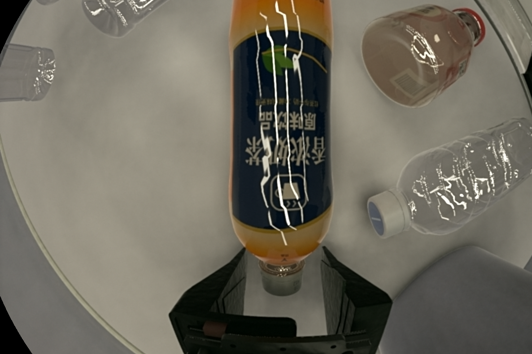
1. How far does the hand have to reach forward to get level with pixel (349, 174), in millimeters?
Something like 11 mm.
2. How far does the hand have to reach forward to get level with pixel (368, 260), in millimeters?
Something like 18 mm.
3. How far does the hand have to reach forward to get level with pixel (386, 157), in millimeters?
Something like 10 mm.
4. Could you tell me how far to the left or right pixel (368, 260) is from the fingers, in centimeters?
7.7 cm to the right or so.
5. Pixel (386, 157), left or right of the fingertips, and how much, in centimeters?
8.3 cm to the right.
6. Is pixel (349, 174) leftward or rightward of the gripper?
My answer: right.
